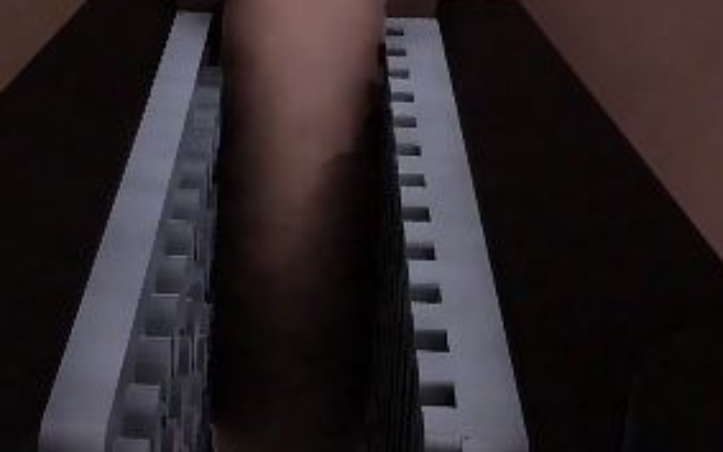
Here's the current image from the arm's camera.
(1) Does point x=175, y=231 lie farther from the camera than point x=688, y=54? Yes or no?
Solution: no
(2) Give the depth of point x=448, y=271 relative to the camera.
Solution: 68 millimetres
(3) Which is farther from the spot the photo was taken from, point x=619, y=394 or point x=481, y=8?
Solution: point x=481, y=8
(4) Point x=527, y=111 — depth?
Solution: 84 millimetres
